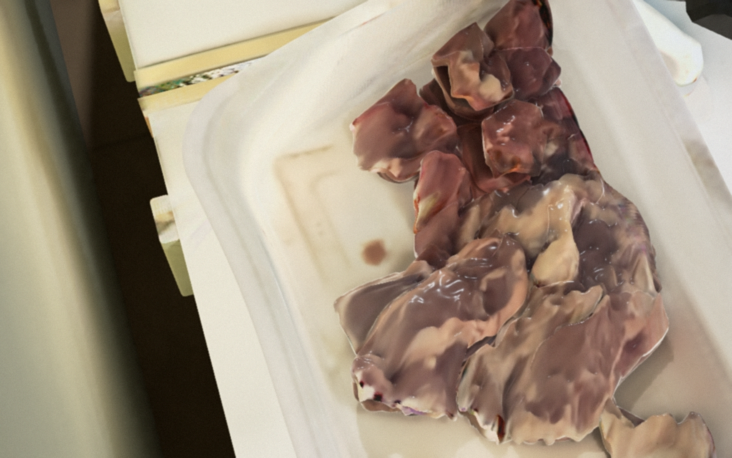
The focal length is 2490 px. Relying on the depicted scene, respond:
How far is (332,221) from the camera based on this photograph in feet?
6.182

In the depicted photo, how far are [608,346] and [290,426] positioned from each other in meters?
0.266

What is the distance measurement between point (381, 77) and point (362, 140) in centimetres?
5.0

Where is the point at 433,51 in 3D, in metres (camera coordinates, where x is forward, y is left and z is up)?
(1.906, -0.052, 0.136)

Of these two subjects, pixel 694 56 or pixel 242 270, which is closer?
pixel 242 270

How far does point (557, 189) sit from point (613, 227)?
5.0 centimetres

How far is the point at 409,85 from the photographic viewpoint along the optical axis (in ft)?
6.155

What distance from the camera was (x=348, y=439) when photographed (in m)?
1.831

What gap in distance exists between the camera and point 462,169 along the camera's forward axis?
72.87 inches

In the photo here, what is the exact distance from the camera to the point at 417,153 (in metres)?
1.872

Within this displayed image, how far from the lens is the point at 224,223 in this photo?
1.733 m

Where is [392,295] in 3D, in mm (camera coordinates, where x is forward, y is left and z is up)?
(1836, -19, -49)

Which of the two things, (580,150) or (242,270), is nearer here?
(242,270)

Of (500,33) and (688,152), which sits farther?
(500,33)

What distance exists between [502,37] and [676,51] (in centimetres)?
13.7

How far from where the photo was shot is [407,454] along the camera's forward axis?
6.012 ft

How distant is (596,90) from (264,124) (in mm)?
257

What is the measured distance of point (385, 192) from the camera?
6.199ft

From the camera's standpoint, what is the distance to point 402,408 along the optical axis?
5.957ft

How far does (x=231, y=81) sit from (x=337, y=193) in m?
0.167

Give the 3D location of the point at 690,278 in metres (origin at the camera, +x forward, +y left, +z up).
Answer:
(1.837, -0.239, -0.036)
